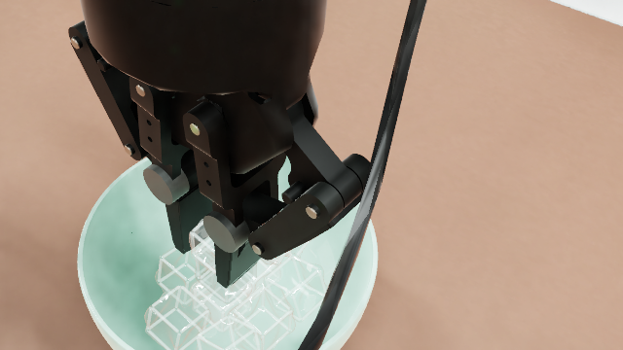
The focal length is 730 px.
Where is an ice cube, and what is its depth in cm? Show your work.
Location: (168, 315)
Endpoints: (155, 341), (196, 297)
Span in the image = sqrt((196 - 155)^2 + (341 - 297)^2) = 60 px
Real span: about 2.9 cm
Depth = focal length * real span / span in the image = 730 * 2.9 / 60 = 35.3 cm
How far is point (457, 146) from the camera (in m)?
0.470
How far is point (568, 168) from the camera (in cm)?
46.4
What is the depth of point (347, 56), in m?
0.522
